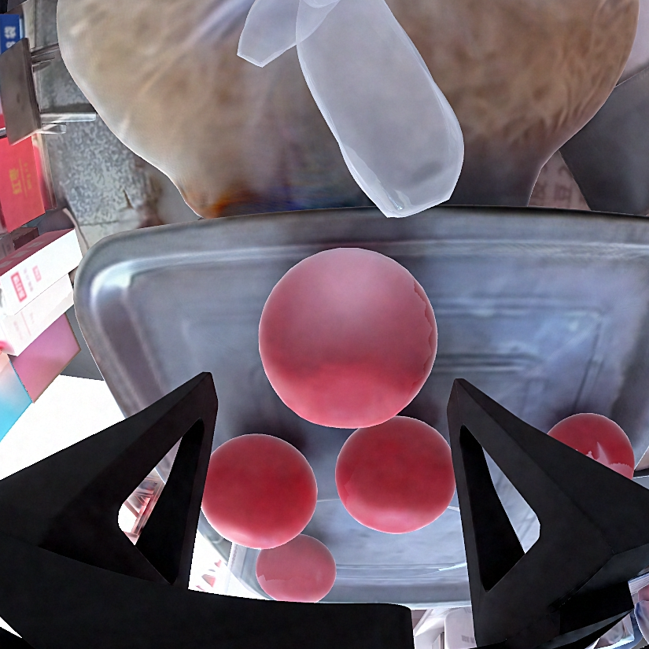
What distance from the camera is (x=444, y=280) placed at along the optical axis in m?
0.14

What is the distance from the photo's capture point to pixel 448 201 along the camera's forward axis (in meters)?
0.16

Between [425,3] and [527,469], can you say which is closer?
[527,469]

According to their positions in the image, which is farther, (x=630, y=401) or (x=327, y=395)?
(x=630, y=401)

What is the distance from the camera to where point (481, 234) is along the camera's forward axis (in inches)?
4.47

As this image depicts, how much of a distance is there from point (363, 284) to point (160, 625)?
90mm

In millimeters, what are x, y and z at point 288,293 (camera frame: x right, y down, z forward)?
(-10, -9, 110)

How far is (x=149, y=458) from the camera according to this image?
0.07 metres

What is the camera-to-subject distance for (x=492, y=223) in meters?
0.11

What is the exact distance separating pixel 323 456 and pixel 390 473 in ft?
0.23

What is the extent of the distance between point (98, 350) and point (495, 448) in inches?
6.66

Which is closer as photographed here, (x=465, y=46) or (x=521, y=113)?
(x=465, y=46)

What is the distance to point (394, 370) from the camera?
10.2cm

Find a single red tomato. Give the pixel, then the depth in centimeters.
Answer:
(344, 333), 9.9 centimeters

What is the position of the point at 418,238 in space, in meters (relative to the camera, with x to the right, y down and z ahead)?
(0.030, -0.027, 0.118)

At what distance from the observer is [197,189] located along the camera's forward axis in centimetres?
18.2

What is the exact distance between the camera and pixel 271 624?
0.04 meters

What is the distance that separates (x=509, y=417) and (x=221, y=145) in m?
0.15
